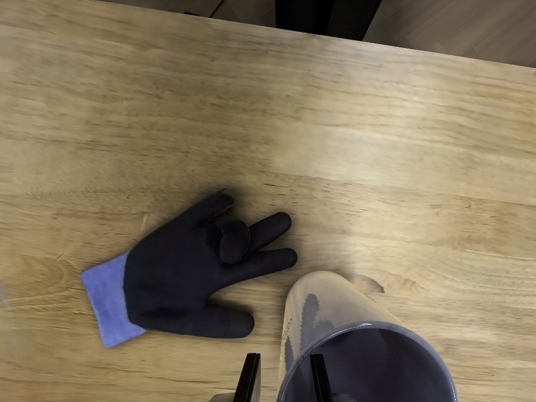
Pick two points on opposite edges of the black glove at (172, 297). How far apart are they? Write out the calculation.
True size ≈ 19.2 cm
Edges: (102, 341), (290, 227)
Size in the image = sqrt((290 - 102)^2 + (341 - 227)^2) = 220 px
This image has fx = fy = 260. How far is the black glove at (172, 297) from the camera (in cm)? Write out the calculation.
Distance = focal length * true size / size in the image = 260 * 19.2 / 220 = 22.7 cm
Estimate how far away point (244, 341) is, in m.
0.238
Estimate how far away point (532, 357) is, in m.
0.252
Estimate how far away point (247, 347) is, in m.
0.238
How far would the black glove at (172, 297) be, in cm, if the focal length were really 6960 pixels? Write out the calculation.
Distance = focal length * true size / size in the image = 6960 * 19.2 / 220 = 607.4 cm
